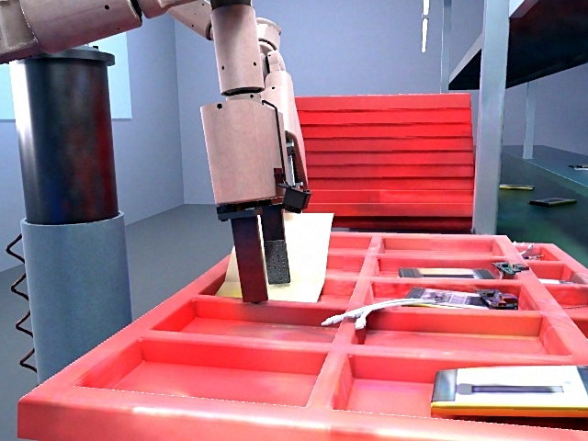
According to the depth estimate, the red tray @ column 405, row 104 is 1046mm from the camera.
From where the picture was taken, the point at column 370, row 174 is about 1092mm away.
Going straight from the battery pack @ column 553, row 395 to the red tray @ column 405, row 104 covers 781mm.
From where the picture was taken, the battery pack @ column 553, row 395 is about 343mm away.
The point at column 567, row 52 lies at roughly 1728mm from the camera.
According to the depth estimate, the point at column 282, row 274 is 626mm from the camera.
